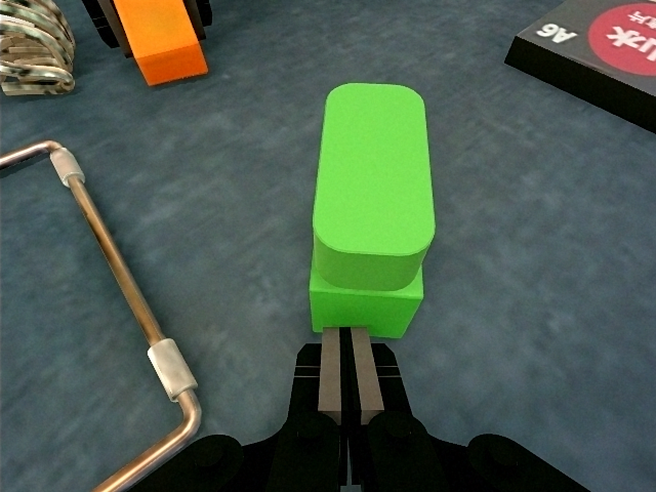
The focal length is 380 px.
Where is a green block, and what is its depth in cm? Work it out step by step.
Location: (395, 217)
Edges: (313, 205), (434, 214)
Size in pixels = √((434 − 313)² + (214 − 205)²) = 121 px
Actual size ≈ 2.9 cm
Distance = focal length × actual size ÷ size in pixels = 380 × 2.9 ÷ 121 = 9.1 cm
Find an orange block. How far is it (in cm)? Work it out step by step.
Location: (164, 38)
Edges: (131, 47), (191, 25)
Size in pixels = √((191 − 131)² + (47 − 25)²) = 64 px
Actual size ≈ 3.1 cm
Distance = focal length × actual size ÷ size in pixels = 380 × 3.1 ÷ 64 = 18.4 cm
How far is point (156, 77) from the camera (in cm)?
19.4
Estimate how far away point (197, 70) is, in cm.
19.9
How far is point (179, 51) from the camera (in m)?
0.19
